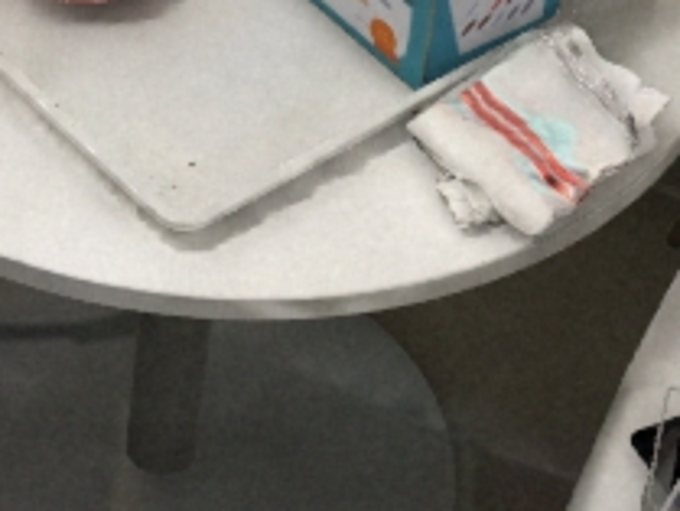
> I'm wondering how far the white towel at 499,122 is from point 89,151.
0.33 metres
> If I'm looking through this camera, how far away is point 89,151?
2.98 metres
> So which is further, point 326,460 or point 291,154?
Point 326,460
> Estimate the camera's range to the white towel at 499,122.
3.03 metres
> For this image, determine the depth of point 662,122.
3.11 metres
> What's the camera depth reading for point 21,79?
3.02 metres
